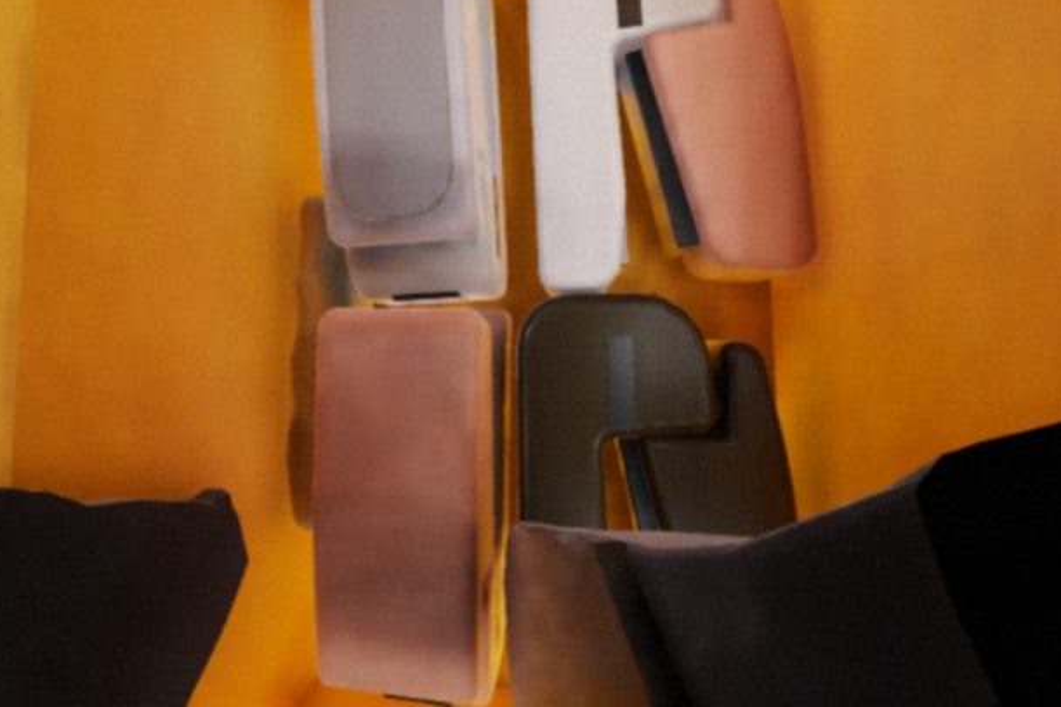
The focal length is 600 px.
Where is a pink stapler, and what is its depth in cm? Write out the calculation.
Position in the image: (405, 424)
Edge pixels: (407, 701), (414, 307)
Size in pixels = √((414 - 407)² + (701 - 307)²) = 394 px
Physical size ≈ 5.6 cm
Depth = focal length · physical size / size in pixels = 600 · 5.6 / 394 = 8.5 cm
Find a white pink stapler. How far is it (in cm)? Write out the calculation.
Position in the image: (742, 101)
Edge pixels: (531, 105), (798, 86)
Size in pixels = √((798 - 531)² + (105 - 86)²) = 268 px
Physical size ≈ 4.2 cm
Depth = focal length · physical size / size in pixels = 600 · 4.2 / 268 = 9.4 cm
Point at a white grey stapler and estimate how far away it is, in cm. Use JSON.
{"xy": [436, 160], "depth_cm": 8.6}
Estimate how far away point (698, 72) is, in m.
0.10
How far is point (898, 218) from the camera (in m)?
0.07
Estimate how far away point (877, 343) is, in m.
0.08
